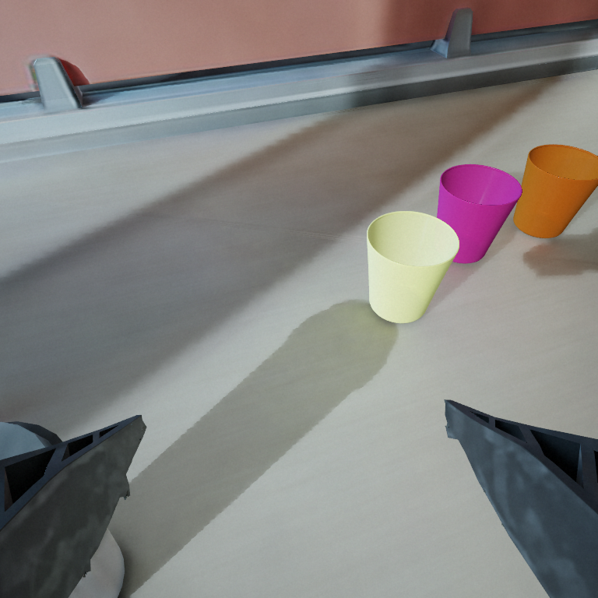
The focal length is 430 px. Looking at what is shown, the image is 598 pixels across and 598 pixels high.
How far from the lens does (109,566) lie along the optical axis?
0.233m

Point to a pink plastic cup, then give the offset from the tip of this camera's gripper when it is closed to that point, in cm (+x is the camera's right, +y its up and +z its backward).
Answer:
(480,202), offset (19.7, 14.2, -34.3)

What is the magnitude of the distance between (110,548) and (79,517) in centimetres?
18.9

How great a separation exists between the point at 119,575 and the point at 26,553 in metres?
0.228

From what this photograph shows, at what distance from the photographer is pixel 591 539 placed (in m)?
0.063

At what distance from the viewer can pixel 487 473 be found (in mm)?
94

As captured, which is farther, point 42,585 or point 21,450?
point 21,450

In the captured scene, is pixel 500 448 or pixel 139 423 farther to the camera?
pixel 139 423

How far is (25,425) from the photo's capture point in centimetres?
20.1

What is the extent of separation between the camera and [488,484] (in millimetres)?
94

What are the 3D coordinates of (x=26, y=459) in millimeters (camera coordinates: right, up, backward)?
(-54, -32, -85)

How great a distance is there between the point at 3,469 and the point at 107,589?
207mm

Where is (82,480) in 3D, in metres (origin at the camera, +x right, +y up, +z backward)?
(-0.043, -0.036, -0.086)

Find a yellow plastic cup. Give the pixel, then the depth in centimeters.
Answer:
[420, 247], 40.4 centimeters

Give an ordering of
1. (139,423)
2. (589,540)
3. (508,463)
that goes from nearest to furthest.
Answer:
1. (589,540)
2. (508,463)
3. (139,423)

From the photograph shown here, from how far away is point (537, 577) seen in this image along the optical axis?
0.077 m

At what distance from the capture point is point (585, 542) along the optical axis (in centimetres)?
6.5

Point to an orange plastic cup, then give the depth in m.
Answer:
(549, 207), 0.454 m

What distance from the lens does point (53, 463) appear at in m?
0.082
